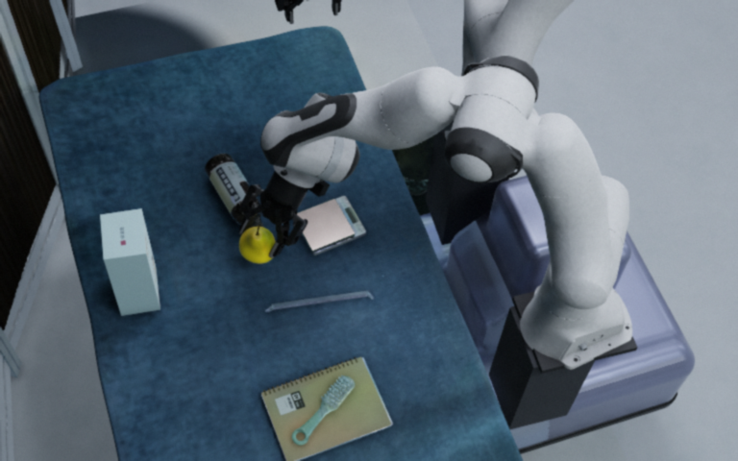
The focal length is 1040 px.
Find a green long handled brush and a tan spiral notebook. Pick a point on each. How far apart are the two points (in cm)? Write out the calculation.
Green long handled brush: pixel (341, 393), depth ≈ 197.7 cm
Tan spiral notebook: pixel (369, 413), depth ≈ 197.5 cm
Offset across the image ≈ 6.5 cm
Depth offset = 197.7 - 197.5 = 0.2 cm
Straight-line distance = √(offset across the image² + depth offset²) = √(6.5² + 0.2²) = 6.5 cm
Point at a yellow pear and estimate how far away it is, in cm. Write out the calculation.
Pixel: (252, 250)
Edge pixels: (252, 262), (260, 226)
Apparent span = √((260 - 252)² + (262 - 226)²) = 37 px
Real span ≈ 7.4 cm
Depth = focal length · real span / apparent span = 1040 · 7.4 / 37 = 208.0 cm
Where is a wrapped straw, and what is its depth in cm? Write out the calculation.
Pixel: (292, 303)
Edge pixels: (270, 306), (371, 294)
Apparent span = √((371 - 270)² + (306 - 294)²) = 102 px
Real span ≈ 20.7 cm
Depth = focal length · real span / apparent span = 1040 · 20.7 / 102 = 211.1 cm
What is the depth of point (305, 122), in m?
1.777
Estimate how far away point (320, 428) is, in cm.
195.3
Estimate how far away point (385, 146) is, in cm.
172.0
